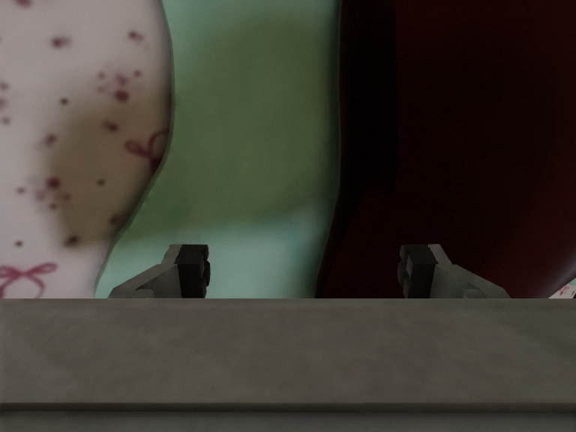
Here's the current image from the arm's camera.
Q1. Depth reading at the spot at x=60, y=222?
A1. Roughly 0.186 metres

Q2. What distance separates the spot at x=226, y=412 from the camera?
A2. Roughly 0.093 metres

Q3. distance from camera to the spot at x=110, y=198?
A3. Roughly 0.192 metres

Q4. What's the camera's distance to the spot at x=460, y=67?
A4. Roughly 0.177 metres

Q5. I'm wondering how far the spot at x=460, y=67 is from the spot at x=226, y=412.
A5. Roughly 0.157 metres

Q6. Estimate the distance between the camera and the spot at x=300, y=77.
A6. Roughly 0.205 metres

Q7. Which sits in front relative to the camera, the spot at x=403, y=39 or the spot at x=177, y=385?
A7. The spot at x=177, y=385

